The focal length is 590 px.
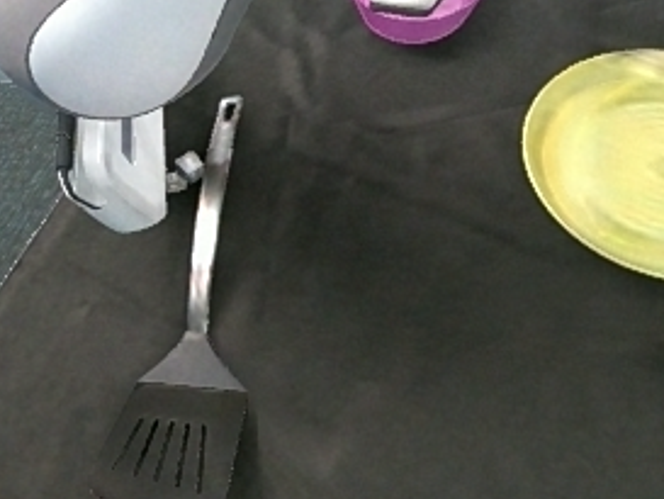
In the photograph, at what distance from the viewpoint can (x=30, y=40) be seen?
0.184 m

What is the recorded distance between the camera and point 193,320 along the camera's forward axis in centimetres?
43.3

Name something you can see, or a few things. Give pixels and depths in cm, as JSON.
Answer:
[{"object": "spatula", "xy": [103, 483], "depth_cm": 36.0}]

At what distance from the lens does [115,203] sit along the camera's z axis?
13.79 inches

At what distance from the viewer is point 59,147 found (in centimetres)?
31.6

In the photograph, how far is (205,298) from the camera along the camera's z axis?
43.4 cm

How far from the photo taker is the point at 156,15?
19.1 centimetres

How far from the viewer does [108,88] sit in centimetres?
20.8
